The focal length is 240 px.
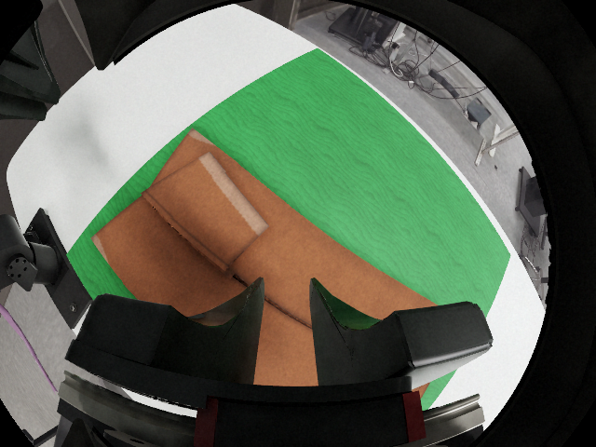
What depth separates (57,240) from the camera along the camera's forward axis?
24.9 cm

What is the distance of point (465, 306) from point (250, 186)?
217mm

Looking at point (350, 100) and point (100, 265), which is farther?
point (350, 100)

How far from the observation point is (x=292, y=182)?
251 mm

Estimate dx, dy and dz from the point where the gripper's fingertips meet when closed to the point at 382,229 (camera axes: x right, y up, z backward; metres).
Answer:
(0.103, 0.025, -0.117)

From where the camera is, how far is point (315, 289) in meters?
0.119

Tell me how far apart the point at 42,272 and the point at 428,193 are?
1.841 feet

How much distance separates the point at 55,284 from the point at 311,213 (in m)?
0.417

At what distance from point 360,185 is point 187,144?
0.652 feet

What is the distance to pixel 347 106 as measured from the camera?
11.29 inches

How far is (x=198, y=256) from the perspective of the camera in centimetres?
21.1

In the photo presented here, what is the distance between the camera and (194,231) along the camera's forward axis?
204 millimetres

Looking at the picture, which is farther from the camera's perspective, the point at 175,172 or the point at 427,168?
the point at 427,168

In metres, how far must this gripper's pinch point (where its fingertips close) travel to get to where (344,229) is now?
0.125

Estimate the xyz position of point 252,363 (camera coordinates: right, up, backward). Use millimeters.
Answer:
(-23, -71, -105)

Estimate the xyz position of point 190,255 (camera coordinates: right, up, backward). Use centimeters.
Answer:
(-10.2, -3.1, -20.9)

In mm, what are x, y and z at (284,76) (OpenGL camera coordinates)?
(-18, 199, -280)

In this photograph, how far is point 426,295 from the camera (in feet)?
0.833

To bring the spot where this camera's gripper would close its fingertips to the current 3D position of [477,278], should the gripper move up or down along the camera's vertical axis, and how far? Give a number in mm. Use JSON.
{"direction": "down", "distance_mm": 50}

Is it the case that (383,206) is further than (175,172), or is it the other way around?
(383,206)

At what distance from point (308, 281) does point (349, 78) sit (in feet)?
0.942

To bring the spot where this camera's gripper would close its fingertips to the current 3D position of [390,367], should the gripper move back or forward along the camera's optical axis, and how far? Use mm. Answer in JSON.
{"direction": "back", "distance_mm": 109}

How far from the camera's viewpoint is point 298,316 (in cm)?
21.4

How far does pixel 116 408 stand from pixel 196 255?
0.649 ft

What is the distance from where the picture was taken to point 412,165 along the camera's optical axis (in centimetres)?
28.6
